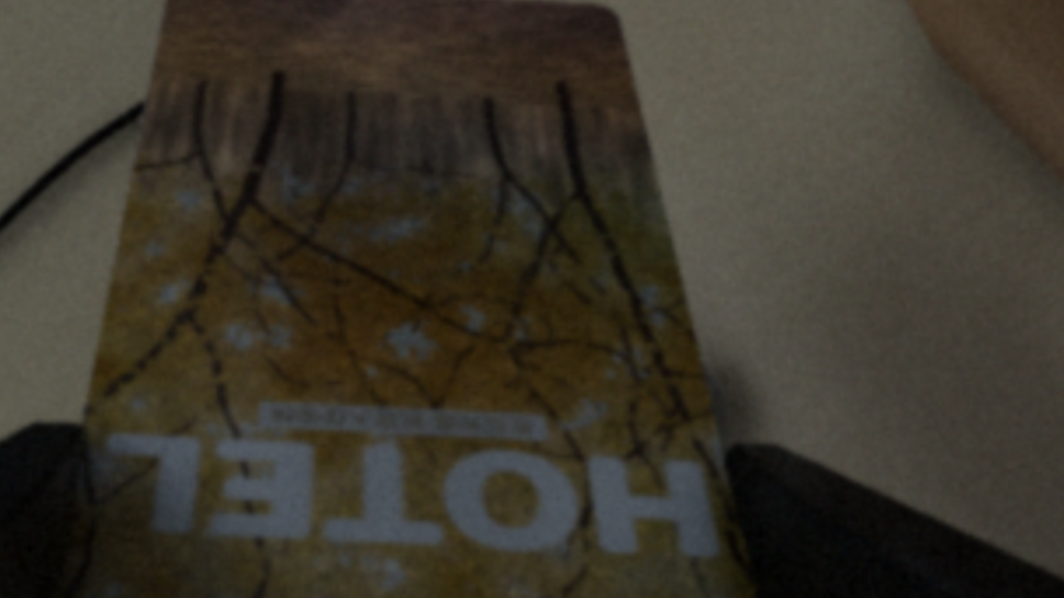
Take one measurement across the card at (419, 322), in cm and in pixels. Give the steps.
Physical size ≈ 5.4 cm
Edges: (105, 309), (695, 334)
Size in the image = sqrt((695 - 105)^2 + (334 - 309)^2) = 591 px
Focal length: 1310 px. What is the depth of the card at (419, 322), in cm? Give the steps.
Depth = focal length * physical size / size in the image = 1310 * 5.4 / 591 = 12.0 cm
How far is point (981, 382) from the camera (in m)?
0.235
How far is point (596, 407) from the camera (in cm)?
11.3
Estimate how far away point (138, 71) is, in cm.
41.8
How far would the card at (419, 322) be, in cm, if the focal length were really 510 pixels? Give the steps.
Depth = focal length * physical size / size in the image = 510 * 5.4 / 591 = 4.7 cm
